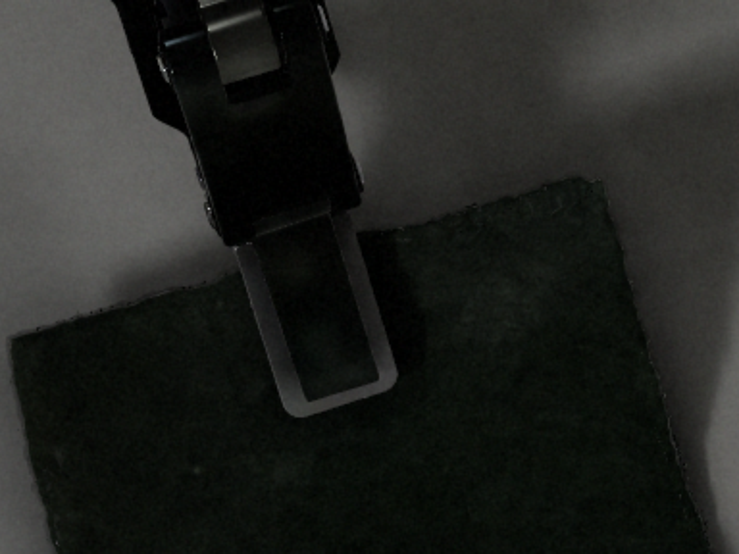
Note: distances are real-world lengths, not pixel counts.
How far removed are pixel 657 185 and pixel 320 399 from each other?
86 millimetres

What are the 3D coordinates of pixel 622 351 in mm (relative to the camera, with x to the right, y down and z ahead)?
(47, 14, 619)

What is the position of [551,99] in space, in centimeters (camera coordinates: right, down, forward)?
(3.6, -3.5, 65.4)

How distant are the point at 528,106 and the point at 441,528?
0.087 metres

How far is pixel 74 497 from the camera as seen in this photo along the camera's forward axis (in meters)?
0.616

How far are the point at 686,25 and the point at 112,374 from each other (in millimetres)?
136

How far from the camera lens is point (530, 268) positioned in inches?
24.04

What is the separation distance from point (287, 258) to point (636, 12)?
106mm

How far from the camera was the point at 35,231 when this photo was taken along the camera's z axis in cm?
65.0

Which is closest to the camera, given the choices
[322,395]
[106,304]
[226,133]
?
[226,133]

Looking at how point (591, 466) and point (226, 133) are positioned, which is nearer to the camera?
point (226, 133)

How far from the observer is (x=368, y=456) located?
62.4 cm

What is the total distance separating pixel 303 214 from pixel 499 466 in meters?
0.080

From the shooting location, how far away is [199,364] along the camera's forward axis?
611 mm

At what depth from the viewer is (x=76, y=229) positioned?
2.134 feet

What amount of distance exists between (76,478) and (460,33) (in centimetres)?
12.0

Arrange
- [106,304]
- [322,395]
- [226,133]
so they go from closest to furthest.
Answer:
[226,133]
[322,395]
[106,304]

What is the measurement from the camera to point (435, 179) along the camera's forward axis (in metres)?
0.652

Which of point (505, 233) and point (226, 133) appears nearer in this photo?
point (226, 133)

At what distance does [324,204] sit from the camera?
57.3cm

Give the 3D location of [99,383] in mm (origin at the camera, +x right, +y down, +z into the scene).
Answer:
(-50, 20, 614)

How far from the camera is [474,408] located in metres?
0.623

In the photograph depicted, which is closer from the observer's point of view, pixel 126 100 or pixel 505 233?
pixel 505 233
